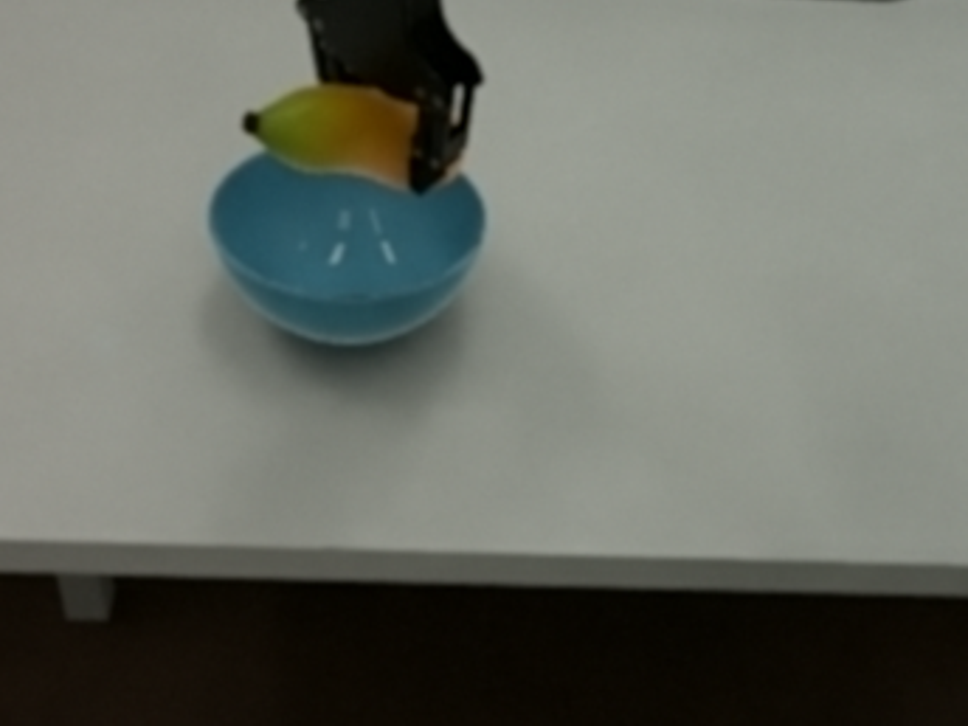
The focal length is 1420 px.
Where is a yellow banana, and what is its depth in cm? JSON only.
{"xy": [375, 136], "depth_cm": 61.2}
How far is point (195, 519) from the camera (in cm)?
67.9
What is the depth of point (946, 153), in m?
0.972
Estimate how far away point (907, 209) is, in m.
0.919
